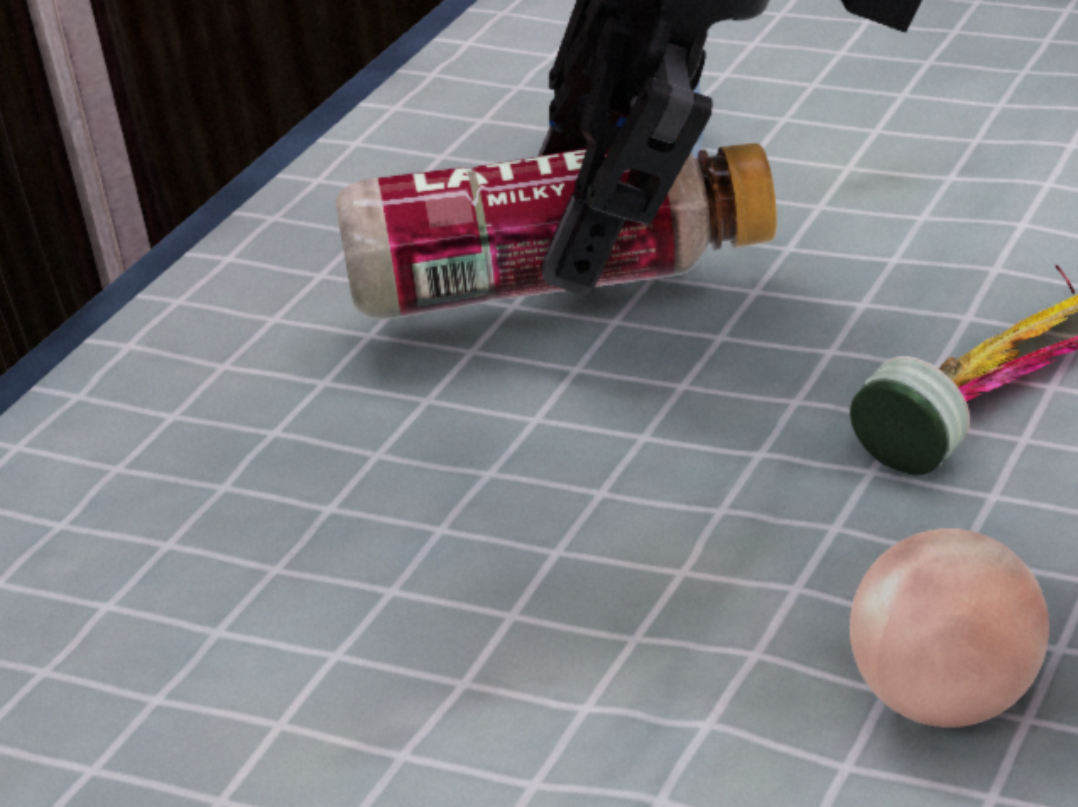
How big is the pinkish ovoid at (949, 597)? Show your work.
Physical size ≈ 6.2 cm
Endpoints: (949, 528), (949, 727)
Apparent size = 727 - 528 = 199 px
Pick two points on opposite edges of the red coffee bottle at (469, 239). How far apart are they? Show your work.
Physical size ≈ 5.4 cm
Endpoints: (459, 167), (478, 303)
Apparent size = sqrt((478 - 459)^2 + (303 - 167)^2) = 137 px
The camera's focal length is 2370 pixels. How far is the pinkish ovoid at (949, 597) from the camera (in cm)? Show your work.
Distance = focal length * physical size / apparent size = 2370 * 6.2 / 199 = 73.8 cm
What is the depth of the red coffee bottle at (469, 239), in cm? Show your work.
Distance = focal length * physical size / apparent size = 2370 * 5.4 / 137 = 93.4 cm
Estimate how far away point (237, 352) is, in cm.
97.4
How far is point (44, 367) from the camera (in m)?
0.98
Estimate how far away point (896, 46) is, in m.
1.18
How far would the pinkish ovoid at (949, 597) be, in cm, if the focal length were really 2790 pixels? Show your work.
Distance = focal length * physical size / apparent size = 2790 * 6.2 / 199 = 86.9 cm
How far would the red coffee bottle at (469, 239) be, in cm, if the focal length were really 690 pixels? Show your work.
Distance = focal length * physical size / apparent size = 690 * 5.4 / 137 = 27.2 cm
